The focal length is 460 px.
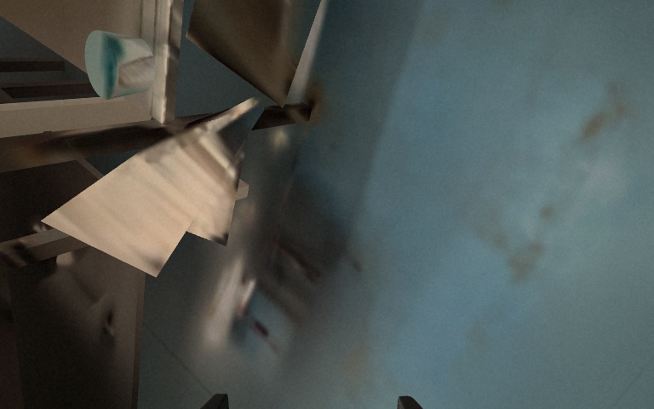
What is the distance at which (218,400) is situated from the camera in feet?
0.319

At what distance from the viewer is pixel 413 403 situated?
97 millimetres

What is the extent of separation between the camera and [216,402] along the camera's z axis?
0.096 m

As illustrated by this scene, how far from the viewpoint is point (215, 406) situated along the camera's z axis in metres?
0.094

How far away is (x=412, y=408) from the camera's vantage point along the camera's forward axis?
9.5cm

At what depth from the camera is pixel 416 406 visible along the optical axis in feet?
0.314
